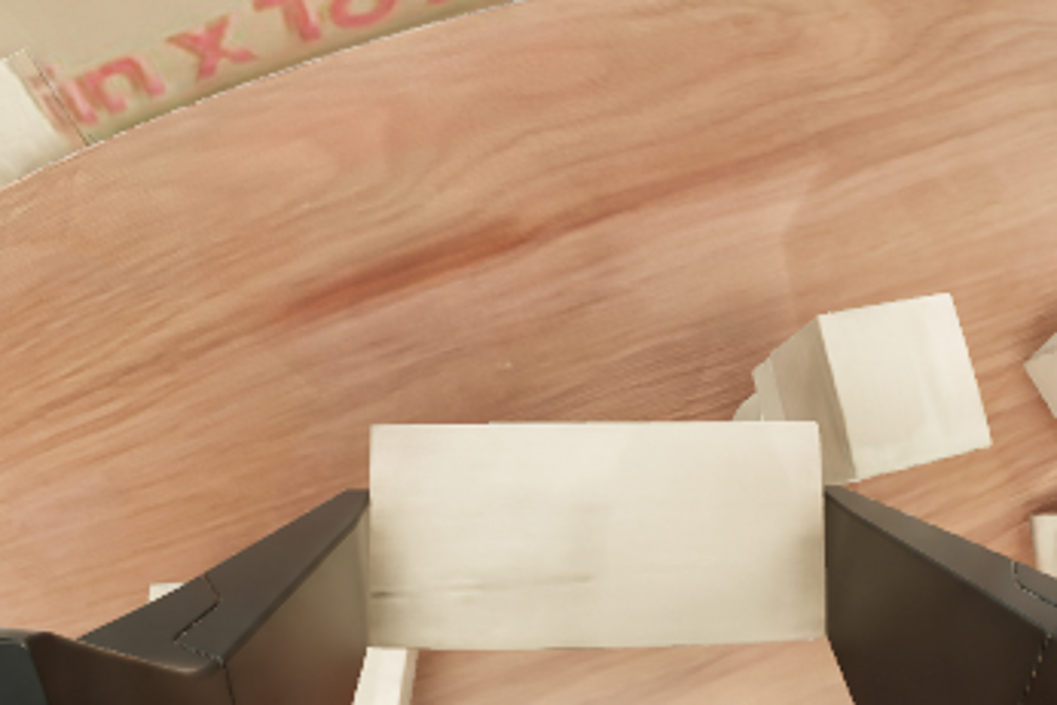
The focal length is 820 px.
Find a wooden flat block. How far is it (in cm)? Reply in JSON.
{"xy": [465, 517], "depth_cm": 10.5}
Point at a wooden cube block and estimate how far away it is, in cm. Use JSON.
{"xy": [902, 407], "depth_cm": 12.9}
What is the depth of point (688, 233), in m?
0.213
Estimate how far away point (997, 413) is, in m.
0.200
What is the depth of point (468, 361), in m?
0.211
